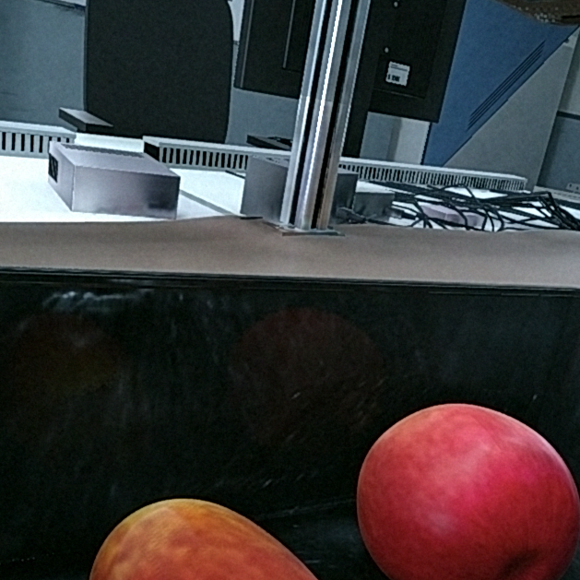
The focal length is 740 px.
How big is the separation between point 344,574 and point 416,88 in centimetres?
156.9

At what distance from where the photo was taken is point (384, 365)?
0.31m

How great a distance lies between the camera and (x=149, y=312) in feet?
0.83

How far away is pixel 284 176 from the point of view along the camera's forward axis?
926 millimetres

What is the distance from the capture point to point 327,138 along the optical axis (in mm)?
816

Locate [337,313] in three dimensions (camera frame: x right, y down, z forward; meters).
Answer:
(0.019, 0.010, 0.288)

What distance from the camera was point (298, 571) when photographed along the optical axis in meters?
0.18

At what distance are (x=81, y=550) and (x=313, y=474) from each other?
0.312 feet

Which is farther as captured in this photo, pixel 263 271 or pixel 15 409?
pixel 263 271

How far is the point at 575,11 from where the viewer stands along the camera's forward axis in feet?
0.68

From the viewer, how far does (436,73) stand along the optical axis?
5.771 feet

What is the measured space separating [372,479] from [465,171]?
1.59 meters

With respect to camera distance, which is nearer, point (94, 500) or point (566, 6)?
point (566, 6)

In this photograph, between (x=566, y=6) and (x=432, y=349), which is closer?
(x=566, y=6)

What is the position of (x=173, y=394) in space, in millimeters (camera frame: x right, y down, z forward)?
(-41, 37, 265)

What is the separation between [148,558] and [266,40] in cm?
136.1

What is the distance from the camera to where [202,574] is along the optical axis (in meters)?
0.17
